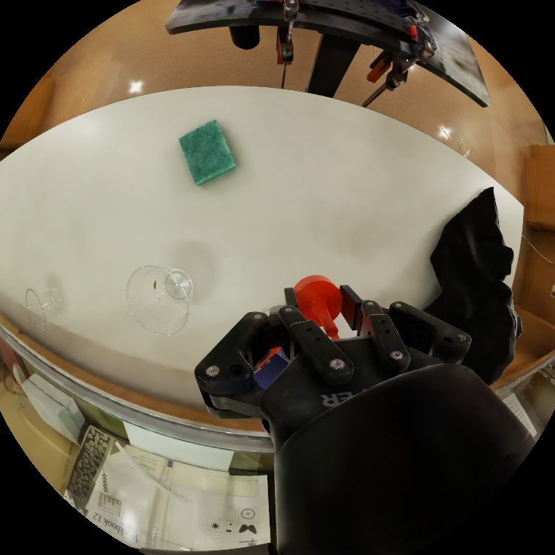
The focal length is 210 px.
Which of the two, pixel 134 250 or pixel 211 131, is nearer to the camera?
pixel 211 131

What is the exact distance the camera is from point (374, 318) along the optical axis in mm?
100

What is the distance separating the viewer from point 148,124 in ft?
0.773

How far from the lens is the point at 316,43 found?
0.720 meters

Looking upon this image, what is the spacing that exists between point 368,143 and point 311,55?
122.5 cm

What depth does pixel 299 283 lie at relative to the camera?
168 millimetres

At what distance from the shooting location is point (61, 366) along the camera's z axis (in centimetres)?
23.8

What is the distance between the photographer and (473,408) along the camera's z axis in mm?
23

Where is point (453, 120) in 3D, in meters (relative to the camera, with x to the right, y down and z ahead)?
(1.279, -1.137, 0.842)

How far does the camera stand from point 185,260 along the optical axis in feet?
0.971

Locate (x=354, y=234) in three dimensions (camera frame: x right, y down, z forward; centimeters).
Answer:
(11.3, -6.3, 29.3)

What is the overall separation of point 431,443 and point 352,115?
366 millimetres

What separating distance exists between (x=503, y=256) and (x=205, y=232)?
21.73 inches

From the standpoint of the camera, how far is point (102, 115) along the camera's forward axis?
0.711ft

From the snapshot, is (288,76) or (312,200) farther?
(288,76)

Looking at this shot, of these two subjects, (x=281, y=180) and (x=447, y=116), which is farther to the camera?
(x=447, y=116)

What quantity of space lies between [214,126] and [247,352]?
0.284m
